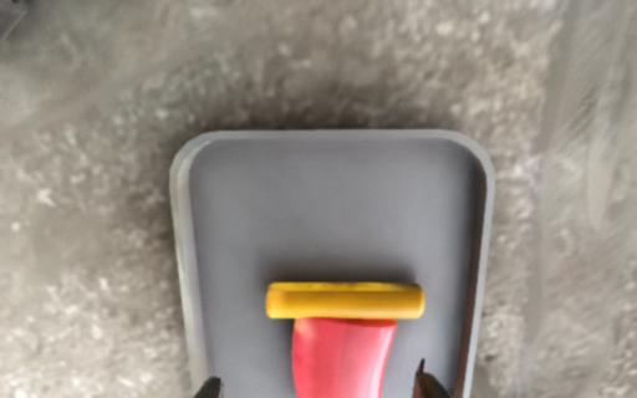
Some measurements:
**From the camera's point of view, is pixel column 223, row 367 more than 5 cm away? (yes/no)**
yes

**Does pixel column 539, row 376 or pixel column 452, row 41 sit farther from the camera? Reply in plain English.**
Pixel column 539, row 376 is the more distant one.

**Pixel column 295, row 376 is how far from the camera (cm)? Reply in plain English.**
Roughly 11.1 cm.

